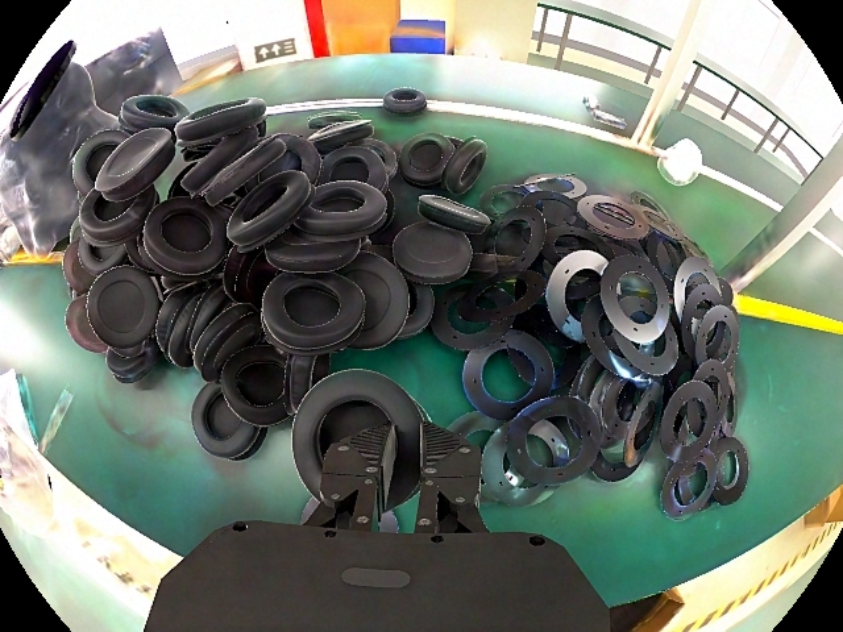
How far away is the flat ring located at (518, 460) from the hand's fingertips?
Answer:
Approximately 159 millimetres
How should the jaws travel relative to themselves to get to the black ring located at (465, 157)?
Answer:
Right: 67 millimetres / up: 289 millimetres / forward: 192 millimetres
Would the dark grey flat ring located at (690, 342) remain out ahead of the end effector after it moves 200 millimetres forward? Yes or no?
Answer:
No
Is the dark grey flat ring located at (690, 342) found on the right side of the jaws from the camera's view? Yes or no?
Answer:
Yes
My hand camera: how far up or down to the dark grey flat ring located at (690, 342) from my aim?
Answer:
Up: 48 millimetres
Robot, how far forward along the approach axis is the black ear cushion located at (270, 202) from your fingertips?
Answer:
Approximately 97 millimetres
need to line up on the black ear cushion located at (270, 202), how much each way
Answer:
Left: 145 millimetres / up: 196 millimetres
